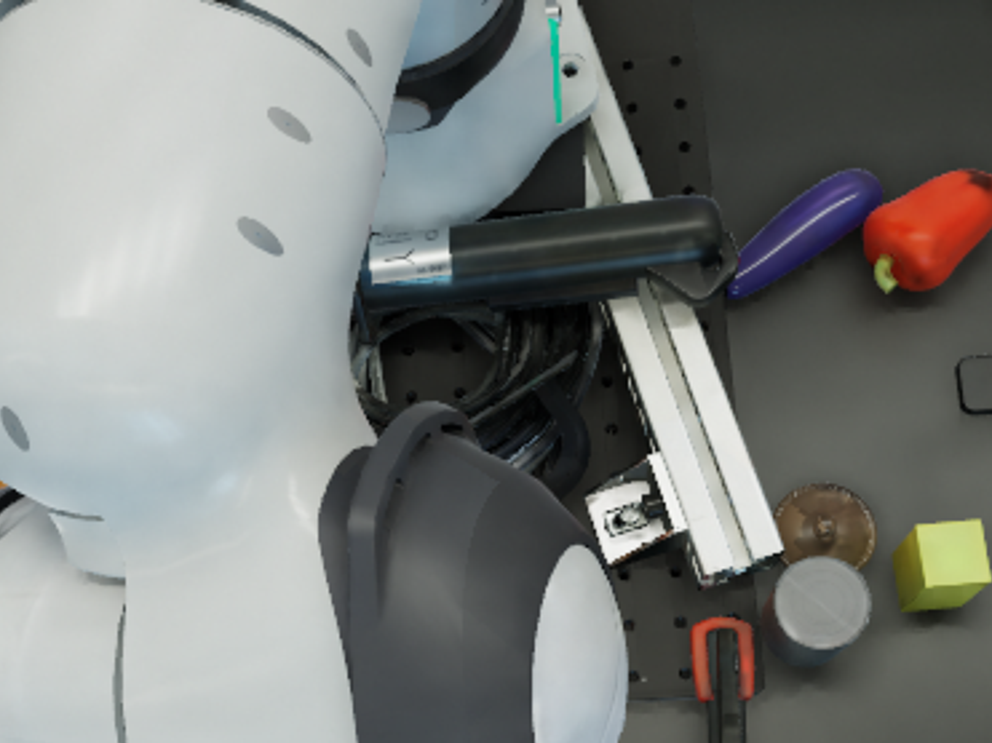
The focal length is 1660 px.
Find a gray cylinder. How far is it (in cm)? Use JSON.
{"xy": [800, 608], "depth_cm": 76.5}
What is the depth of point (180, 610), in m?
0.41
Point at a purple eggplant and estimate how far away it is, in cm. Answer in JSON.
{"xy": [784, 252], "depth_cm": 85.0}
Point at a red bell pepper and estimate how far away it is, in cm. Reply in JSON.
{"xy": [910, 239], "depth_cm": 81.6}
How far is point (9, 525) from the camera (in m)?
0.46
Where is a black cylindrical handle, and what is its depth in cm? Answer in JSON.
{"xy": [600, 265], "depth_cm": 79.5}
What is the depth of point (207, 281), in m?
0.38
